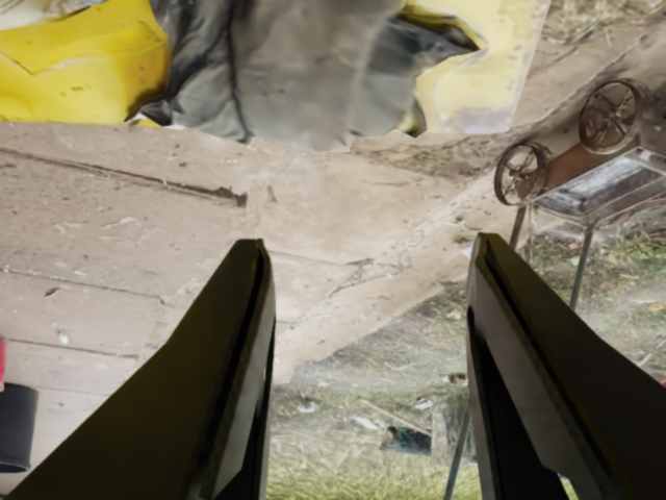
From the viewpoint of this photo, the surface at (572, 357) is 8 centimetres away.
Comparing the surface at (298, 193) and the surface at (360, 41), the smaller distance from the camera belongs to the surface at (360, 41).
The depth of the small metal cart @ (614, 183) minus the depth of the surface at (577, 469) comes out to 175 centimetres.
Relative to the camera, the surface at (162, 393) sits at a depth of 8 centimetres.
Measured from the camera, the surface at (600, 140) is 167 centimetres away.
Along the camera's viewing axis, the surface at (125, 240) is 182 centimetres out.
